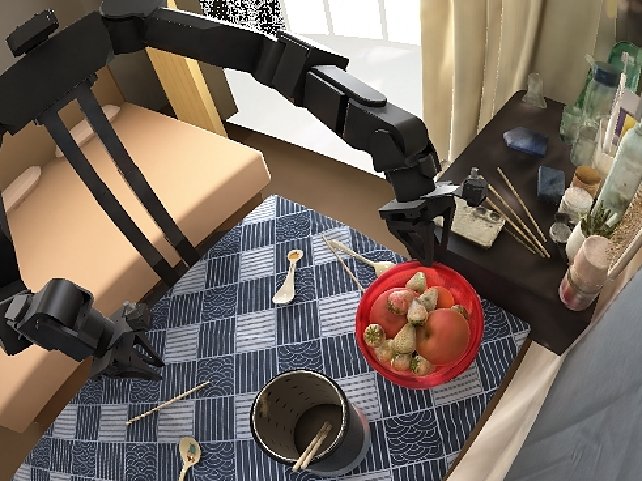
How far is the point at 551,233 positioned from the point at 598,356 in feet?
0.909

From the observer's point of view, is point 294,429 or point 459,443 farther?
point 294,429

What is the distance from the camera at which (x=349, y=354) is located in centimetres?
52.3

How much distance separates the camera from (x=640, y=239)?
255 mm

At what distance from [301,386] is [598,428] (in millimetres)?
323

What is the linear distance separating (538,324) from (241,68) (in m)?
0.715

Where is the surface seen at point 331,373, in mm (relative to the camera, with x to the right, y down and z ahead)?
(14, 205, 513)

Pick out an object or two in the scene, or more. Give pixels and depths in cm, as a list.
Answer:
- flat blue block (515, 136): 67.7 cm
- white strawberry (403, 339): 43.5 cm
- large round fruit (454, 332): 40.8 cm

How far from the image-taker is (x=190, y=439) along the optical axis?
1.516ft

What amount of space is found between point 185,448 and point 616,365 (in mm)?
582

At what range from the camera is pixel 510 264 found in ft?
1.602

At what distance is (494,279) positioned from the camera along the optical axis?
0.495m

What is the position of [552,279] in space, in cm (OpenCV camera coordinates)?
(35.7, 5.7, 45.3)

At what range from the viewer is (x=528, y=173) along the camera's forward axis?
2.001 feet

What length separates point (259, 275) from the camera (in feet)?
2.197

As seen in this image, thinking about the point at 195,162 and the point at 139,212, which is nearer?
the point at 139,212

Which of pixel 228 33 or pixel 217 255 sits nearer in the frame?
pixel 228 33

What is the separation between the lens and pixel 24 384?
3.217 ft
